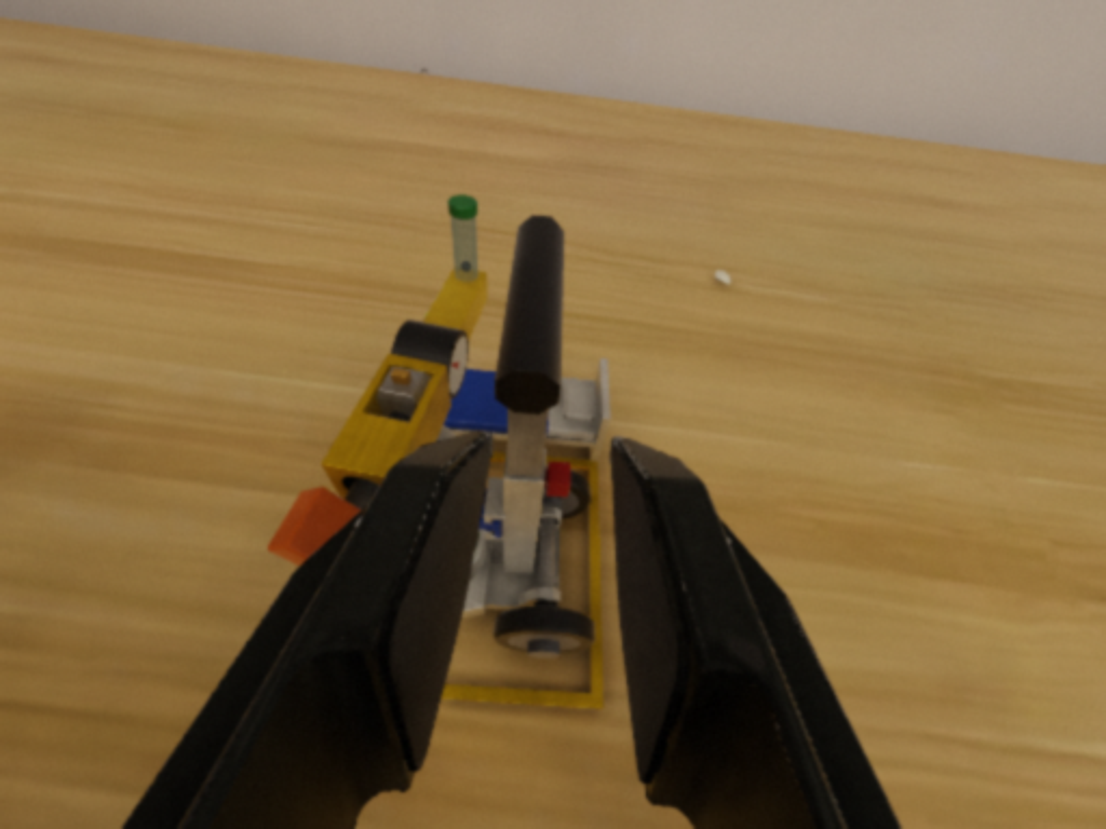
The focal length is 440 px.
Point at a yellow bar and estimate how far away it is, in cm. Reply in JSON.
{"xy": [363, 432], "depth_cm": 11.7}
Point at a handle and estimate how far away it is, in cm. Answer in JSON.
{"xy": [538, 372], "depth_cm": 8.2}
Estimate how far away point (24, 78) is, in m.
0.636
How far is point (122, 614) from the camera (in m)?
0.219
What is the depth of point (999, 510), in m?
0.302
